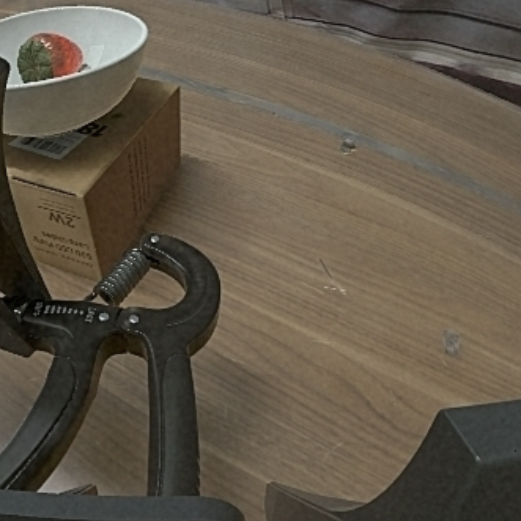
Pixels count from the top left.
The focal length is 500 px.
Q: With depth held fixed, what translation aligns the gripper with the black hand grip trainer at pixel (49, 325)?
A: Left 2.2 inches / up 1.0 inches.
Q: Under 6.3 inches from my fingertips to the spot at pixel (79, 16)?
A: No.
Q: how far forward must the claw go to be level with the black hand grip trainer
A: Approx. 2.7 inches.
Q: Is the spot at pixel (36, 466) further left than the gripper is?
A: Yes.
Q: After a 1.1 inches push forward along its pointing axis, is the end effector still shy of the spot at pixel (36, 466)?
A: No.
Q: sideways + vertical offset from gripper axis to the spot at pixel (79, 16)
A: Left 3.1 inches / up 6.7 inches.
